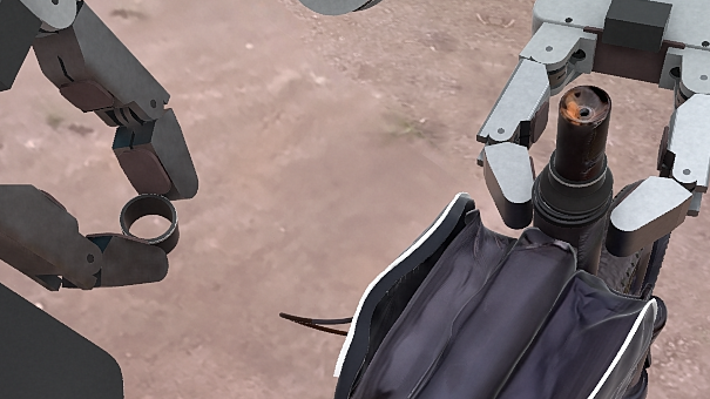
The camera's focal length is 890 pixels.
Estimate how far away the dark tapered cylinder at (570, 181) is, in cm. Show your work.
True size ≈ 4.5 cm
Edge pixels: (539, 180), (613, 183)
Size in the image = sqrt((613 - 539)^2 + (183 - 180)^2) = 74 px
Distance = focal length * true size / size in the image = 890 * 4.5 / 74 = 54.1 cm
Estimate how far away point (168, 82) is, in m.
2.07
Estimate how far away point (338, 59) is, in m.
2.21
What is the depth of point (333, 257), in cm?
175.1
